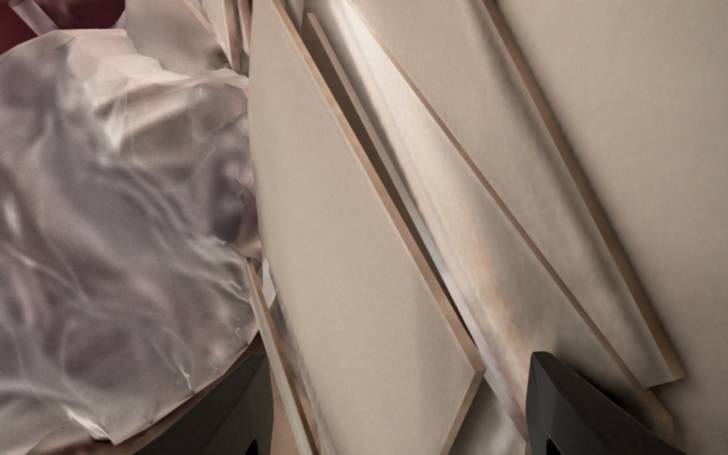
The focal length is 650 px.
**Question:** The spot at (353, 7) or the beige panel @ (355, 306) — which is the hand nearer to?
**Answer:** the beige panel @ (355, 306)

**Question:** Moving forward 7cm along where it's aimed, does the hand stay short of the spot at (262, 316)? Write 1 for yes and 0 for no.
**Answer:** 1

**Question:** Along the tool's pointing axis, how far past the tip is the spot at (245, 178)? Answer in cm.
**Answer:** 18cm

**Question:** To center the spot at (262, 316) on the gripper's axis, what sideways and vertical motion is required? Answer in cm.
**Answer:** 6cm to the left, 10cm down

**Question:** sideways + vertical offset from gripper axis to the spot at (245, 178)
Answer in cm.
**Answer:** 6cm to the left, 4cm down

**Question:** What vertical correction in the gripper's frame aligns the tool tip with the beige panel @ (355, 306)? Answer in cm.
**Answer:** 2cm down

